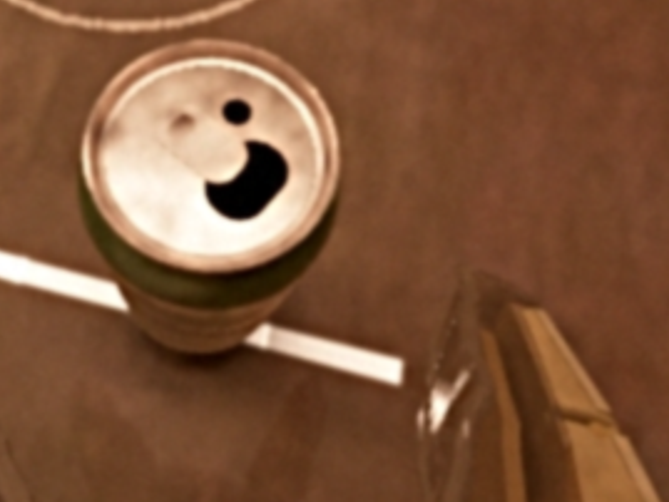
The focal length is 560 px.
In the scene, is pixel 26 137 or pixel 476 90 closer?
pixel 26 137

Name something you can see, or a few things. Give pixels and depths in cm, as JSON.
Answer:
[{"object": "green soda can", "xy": [244, 224], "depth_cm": 12.1}]

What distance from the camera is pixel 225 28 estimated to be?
0.889 feet

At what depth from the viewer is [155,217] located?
0.382 feet

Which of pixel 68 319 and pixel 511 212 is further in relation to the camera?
pixel 511 212

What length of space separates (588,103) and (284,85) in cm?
21.7

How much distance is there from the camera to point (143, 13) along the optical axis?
26.2 centimetres

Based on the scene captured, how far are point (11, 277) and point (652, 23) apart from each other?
34.0cm

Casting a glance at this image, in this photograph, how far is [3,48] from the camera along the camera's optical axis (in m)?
0.24

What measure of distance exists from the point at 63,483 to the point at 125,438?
27mm

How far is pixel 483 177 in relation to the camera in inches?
11.03

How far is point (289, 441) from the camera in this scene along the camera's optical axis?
22.8cm

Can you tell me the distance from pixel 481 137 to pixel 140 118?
0.20m

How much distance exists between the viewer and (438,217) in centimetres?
26.9

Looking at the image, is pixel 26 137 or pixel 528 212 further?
pixel 528 212

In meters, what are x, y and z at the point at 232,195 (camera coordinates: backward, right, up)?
(-0.122, -0.023, 0.012)

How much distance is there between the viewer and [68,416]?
208mm

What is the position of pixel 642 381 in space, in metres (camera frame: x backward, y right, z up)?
(-0.270, 0.112, -0.047)
